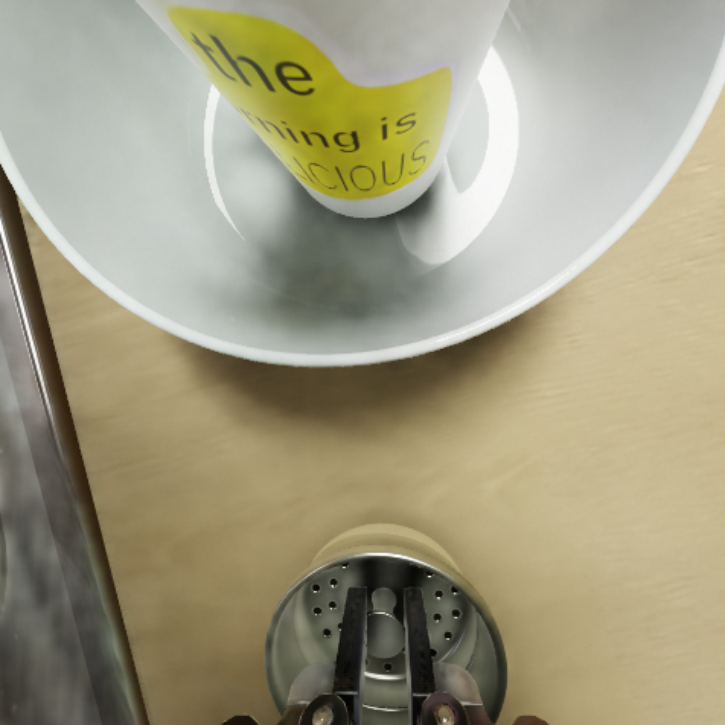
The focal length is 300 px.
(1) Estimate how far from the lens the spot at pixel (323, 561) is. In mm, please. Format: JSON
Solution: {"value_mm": 103}
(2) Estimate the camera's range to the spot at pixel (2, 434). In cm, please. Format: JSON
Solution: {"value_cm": 17.2}
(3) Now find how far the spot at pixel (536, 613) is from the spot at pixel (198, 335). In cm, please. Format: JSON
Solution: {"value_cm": 16.9}
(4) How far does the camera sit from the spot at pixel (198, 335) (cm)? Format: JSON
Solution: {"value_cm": 7.4}
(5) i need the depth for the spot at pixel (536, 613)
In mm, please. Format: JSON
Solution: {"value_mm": 127}
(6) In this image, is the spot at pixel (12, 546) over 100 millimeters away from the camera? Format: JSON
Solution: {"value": true}
